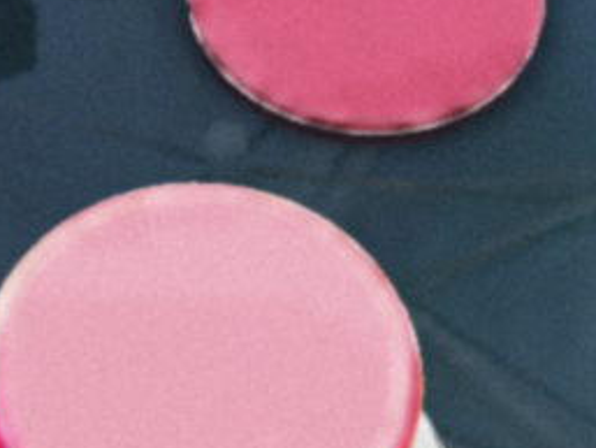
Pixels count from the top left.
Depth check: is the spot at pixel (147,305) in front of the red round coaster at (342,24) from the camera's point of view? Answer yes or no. yes
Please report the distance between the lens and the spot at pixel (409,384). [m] about 0.131 m
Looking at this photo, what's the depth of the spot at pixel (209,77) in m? about 0.372 m
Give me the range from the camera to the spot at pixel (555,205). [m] about 0.357 m
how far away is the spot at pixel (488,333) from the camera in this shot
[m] about 0.337 m
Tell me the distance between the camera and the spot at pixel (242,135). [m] about 0.363 m
